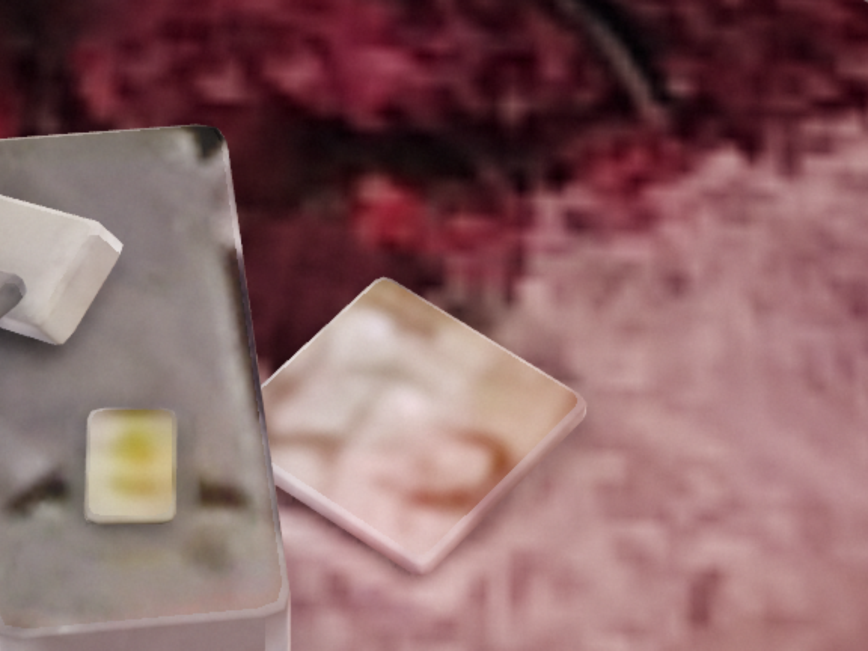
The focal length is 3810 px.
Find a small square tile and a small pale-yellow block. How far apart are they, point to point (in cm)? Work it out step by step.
Small square tile: pixel (398, 418), depth ≈ 119.6 cm
Small pale-yellow block: pixel (143, 463), depth ≈ 108.5 cm
Gap across the image ≈ 7.2 cm
Depth gap = 119.6 - 108.5 = 11.1 cm
Straight-line distance = sqrt(gap across the image^2 + depth gap^2) = sqrt(7.2^2 + 11.1^2) = 13.2 cm
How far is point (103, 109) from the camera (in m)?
1.293
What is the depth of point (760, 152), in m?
1.287
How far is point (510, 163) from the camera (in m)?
1.281
